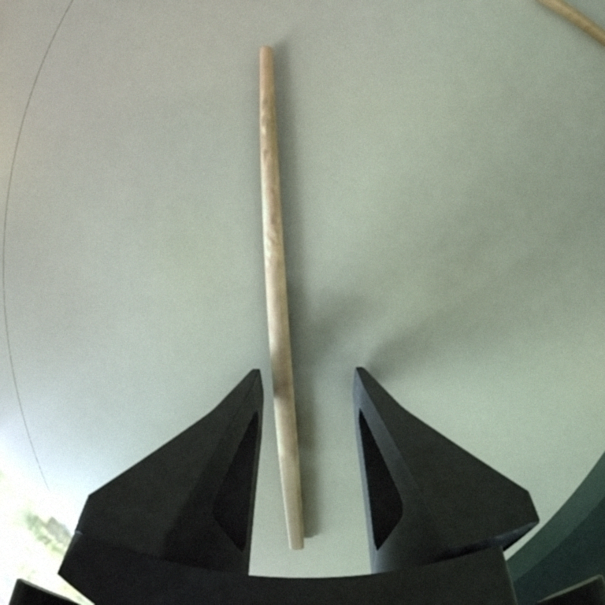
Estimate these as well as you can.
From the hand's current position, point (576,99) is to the right.
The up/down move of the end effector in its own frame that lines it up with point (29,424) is 3.3 inches down.
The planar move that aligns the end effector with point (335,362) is 0.4 inches to the right and 0.2 inches up.
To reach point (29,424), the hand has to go left.
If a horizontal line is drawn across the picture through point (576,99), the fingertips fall below it.
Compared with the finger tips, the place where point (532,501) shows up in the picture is lower.
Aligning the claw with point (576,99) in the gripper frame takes 4.5 inches to the right and 4.7 inches up.
